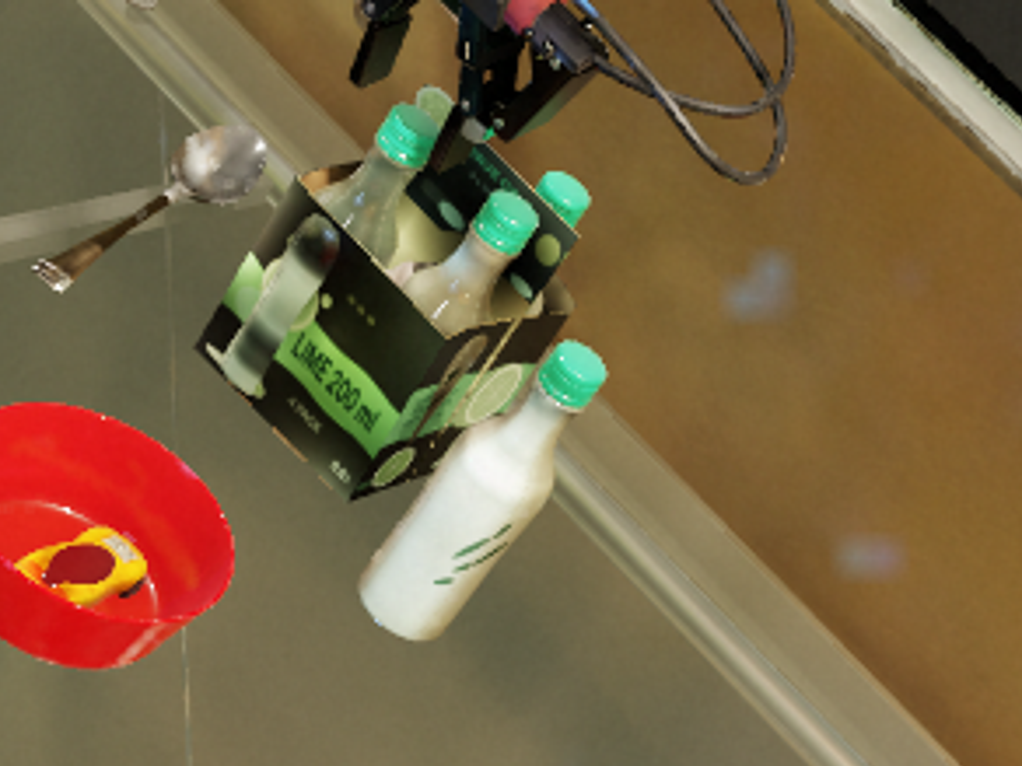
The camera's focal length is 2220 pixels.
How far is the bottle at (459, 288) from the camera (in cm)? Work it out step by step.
Actual size ≈ 4.6 cm
Edge pixels: (427, 318), (499, 252)
Size in the image = √((499 - 427)² + (318 - 252)²) = 98 px
Depth = focal length · actual size / size in the image = 2220 · 4.6 / 98 = 104.2 cm
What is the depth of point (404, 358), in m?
1.03
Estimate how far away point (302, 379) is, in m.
1.06
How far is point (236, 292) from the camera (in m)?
1.06
